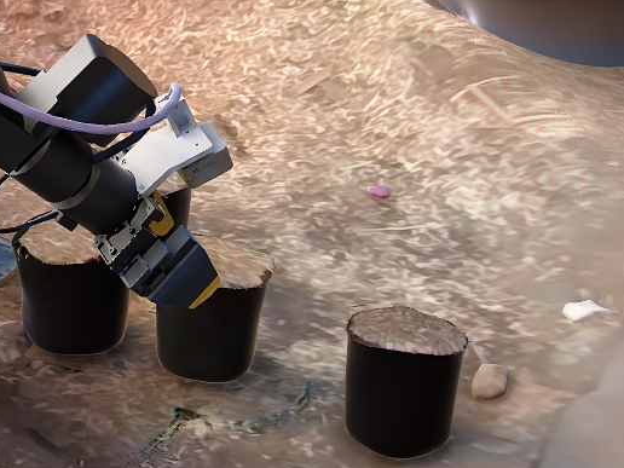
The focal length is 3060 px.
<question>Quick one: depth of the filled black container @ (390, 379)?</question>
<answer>2.49 meters</answer>
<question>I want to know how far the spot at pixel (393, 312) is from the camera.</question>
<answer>2.54 meters</answer>
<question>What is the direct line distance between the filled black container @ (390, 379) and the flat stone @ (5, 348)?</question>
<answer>0.36 meters</answer>
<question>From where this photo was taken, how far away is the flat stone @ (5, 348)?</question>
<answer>2.63 meters</answer>
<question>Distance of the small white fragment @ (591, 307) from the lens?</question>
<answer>2.72 meters</answer>
